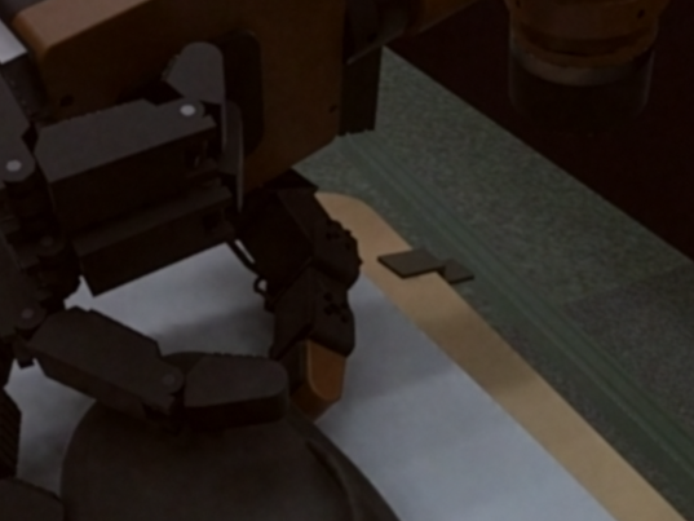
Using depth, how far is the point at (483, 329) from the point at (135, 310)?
17.3 centimetres
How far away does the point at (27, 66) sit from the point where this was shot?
31.1 centimetres
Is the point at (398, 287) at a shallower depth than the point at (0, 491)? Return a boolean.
false
